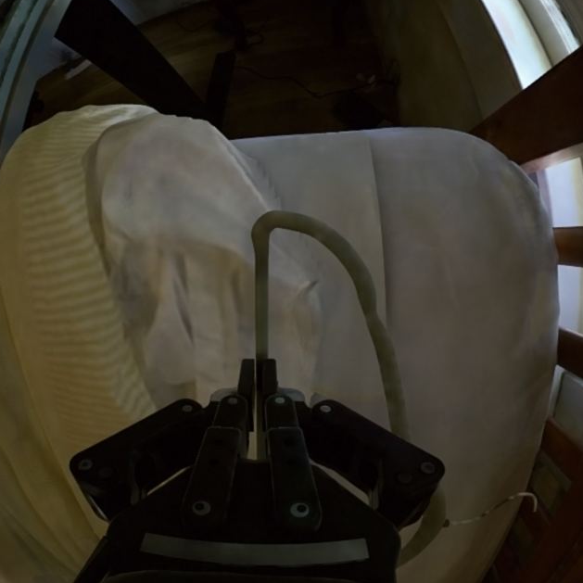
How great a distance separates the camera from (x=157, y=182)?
141 millimetres

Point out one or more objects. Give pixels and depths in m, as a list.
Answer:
- clothes hanger (280, 220): 0.161 m

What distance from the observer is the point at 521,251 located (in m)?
0.205

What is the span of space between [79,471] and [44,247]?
174 mm

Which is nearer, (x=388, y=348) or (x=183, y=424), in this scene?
(x=183, y=424)

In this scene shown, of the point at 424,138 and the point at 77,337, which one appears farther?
the point at 424,138

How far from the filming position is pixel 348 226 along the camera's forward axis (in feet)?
0.707

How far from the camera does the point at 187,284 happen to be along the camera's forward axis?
0.167 m

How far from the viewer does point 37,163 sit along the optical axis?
16.1cm

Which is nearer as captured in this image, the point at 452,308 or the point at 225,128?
the point at 452,308

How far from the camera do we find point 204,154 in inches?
6.11

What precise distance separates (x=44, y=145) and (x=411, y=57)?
0.885 metres

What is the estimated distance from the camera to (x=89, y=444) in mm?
197

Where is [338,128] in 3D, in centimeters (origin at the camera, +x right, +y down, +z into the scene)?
(16.5, -54.3, 92.6)

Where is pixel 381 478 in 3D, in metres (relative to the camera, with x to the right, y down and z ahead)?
(0.030, 0.060, 0.084)

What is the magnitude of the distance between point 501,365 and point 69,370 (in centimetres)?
34.9

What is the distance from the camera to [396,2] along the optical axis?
572mm

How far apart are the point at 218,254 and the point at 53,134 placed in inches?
7.45
